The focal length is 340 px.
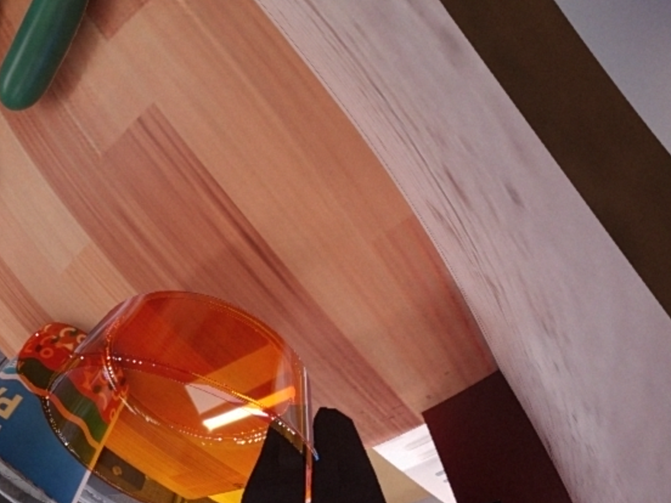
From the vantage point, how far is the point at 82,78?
0.287ft

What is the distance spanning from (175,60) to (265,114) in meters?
0.037

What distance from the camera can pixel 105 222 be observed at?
0.365 ft

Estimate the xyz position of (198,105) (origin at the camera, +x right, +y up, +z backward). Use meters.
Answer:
(-0.044, 0.048, -0.098)

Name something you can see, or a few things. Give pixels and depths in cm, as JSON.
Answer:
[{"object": "orange clear bowl", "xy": [174, 435], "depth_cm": 11.8}, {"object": "green cucumber", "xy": [21, 84], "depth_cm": 6.8}]

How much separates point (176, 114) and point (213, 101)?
1.4cm

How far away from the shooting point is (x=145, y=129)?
9.9 cm

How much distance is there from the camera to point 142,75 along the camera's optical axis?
0.300ft

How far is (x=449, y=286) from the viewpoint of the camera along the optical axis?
134 mm

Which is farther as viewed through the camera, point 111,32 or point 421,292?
point 421,292

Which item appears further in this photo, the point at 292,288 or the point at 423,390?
the point at 423,390

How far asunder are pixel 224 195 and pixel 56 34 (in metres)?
0.084

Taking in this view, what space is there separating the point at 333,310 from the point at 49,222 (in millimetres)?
128

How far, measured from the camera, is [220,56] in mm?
92

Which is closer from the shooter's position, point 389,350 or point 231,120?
point 231,120

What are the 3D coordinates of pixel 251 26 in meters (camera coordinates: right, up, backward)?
(-0.025, 0.071, -0.089)

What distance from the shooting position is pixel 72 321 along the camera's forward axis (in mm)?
129

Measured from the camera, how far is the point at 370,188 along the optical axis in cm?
11.5
